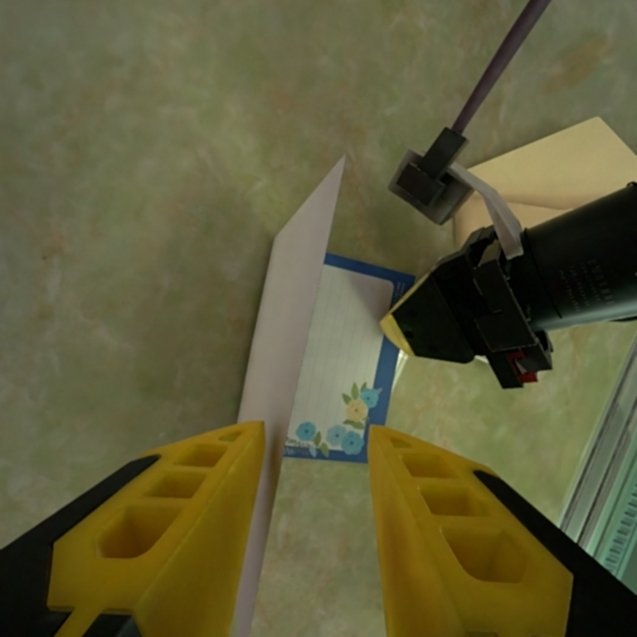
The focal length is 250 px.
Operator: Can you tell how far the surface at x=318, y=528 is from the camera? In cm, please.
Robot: 21.1 cm
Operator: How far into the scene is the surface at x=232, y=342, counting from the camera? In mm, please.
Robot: 192 mm
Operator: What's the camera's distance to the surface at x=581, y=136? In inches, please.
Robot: 8.3 in
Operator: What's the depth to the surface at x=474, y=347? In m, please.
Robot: 0.154 m
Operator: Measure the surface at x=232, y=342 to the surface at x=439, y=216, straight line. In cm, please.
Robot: 16.3 cm
